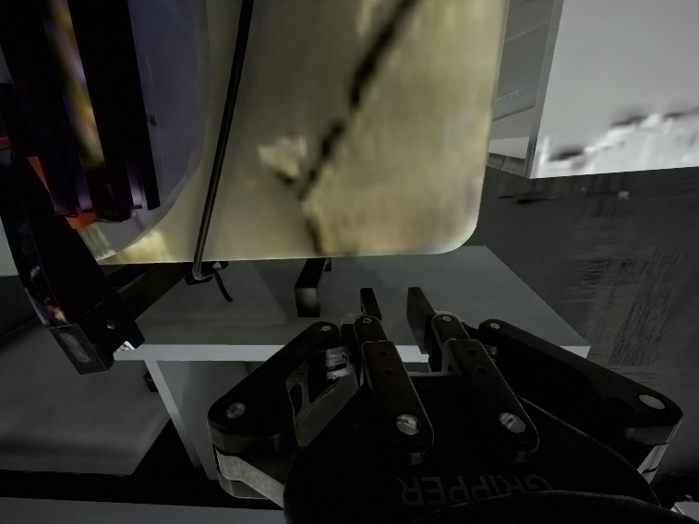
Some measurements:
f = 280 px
depth to point column 177, row 425: 26 cm
which nearer point column 468, row 285 or point column 150, row 144: Point column 150, row 144
farther object (point column 137, row 496 | point column 528, row 495): Point column 137, row 496
depth at point column 275, row 456: 7 cm
